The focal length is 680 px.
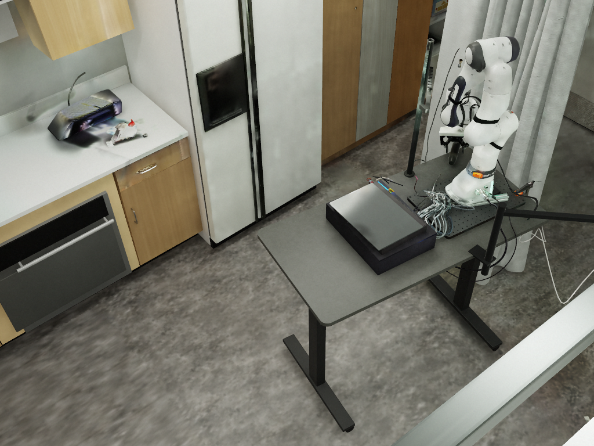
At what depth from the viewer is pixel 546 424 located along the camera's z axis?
3.396m

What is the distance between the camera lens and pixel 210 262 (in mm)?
4198

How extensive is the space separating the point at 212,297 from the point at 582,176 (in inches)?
103.85

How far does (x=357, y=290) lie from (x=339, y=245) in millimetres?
258

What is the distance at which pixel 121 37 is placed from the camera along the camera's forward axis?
3.844 m

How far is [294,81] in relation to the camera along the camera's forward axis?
3.814m

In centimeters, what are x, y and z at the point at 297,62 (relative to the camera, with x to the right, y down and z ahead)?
(0.5, -88.4, 374.8)

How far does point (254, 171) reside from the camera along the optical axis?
4039 mm

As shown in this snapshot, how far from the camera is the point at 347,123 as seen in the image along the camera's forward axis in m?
4.605

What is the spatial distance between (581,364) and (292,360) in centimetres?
154.6

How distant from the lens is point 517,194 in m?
3.051

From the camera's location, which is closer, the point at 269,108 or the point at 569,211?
the point at 269,108

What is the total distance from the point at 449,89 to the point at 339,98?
134.7 centimetres

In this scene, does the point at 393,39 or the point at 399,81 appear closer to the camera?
the point at 393,39

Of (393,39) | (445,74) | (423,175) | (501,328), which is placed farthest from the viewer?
(393,39)

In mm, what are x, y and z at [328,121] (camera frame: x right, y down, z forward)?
(207, -663, 4455)

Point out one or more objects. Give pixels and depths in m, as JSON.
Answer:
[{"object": "kitchen drawer", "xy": [136, 175], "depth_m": 3.631}, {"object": "black box", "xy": [419, 248], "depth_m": 2.869}, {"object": "kitchen cabinet door", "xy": [165, 197], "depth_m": 3.870}]

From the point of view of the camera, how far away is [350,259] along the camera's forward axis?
2892 mm
